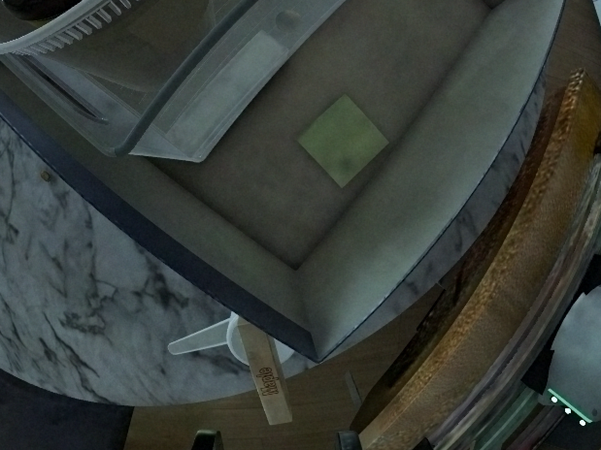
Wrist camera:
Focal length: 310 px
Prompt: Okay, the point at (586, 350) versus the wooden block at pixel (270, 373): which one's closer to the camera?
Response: the wooden block at pixel (270, 373)

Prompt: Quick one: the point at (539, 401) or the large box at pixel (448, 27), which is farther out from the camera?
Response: the point at (539, 401)

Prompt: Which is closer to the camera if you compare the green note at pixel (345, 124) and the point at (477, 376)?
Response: the green note at pixel (345, 124)

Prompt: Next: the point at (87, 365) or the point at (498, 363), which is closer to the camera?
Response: the point at (87, 365)

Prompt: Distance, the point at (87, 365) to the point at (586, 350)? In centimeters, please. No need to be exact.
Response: 49 centimeters

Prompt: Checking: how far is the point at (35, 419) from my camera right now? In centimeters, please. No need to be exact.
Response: 36 centimeters

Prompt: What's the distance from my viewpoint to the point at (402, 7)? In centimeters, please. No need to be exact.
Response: 20 centimeters

